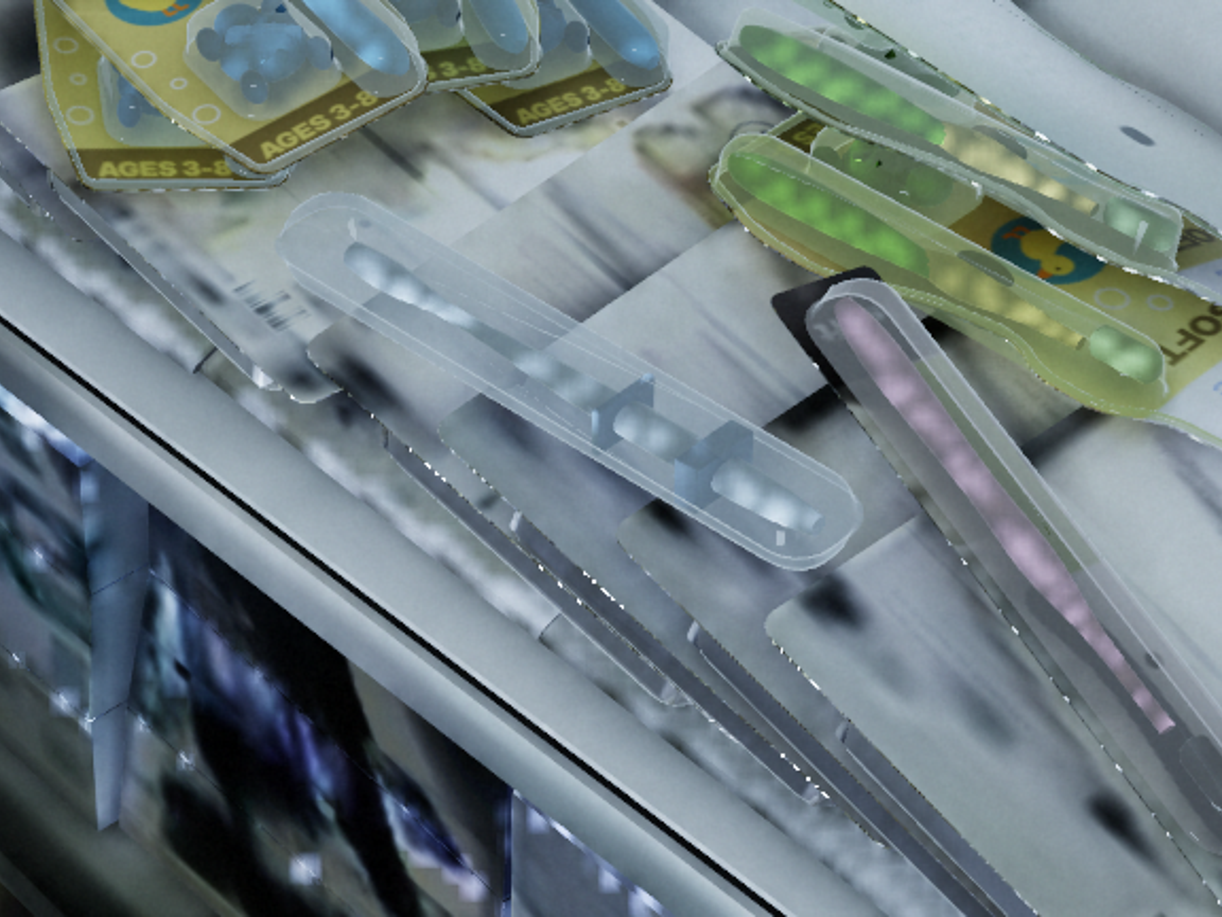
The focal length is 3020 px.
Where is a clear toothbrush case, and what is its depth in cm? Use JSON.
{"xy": [616, 402], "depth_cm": 83.8}
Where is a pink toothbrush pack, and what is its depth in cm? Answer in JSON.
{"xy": [966, 461], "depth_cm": 82.7}
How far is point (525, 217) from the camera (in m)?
0.95
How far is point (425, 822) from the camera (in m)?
1.09
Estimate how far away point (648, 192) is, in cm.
96.9
